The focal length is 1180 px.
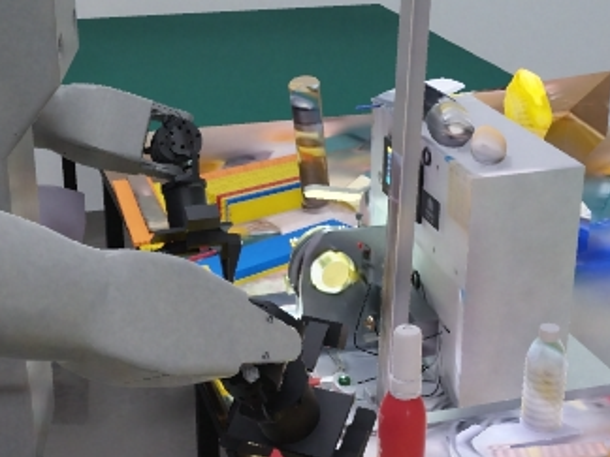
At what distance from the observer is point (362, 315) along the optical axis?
65.84 inches

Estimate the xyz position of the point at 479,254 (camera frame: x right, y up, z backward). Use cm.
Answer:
(21.6, -3.3, -146.4)

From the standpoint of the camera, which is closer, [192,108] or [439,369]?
[439,369]

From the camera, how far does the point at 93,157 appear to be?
1583 mm

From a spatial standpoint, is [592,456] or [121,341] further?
[592,456]

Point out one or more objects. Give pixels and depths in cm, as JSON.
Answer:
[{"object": "red bottle", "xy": [398, 446], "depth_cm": 139.6}]

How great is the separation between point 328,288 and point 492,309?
250 mm

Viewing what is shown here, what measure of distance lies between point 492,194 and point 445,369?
26.6 cm

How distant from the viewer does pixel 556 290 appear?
1.52 m

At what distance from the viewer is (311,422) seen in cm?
104.4

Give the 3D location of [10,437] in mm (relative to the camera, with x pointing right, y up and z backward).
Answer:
(-335, -238, -1356)

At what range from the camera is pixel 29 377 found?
133.4 cm

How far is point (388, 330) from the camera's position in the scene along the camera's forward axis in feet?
4.84

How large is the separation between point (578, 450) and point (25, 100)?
0.79m

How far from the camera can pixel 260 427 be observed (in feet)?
3.45

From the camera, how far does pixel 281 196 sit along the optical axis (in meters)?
2.24

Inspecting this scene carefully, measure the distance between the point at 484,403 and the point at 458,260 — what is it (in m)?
0.20
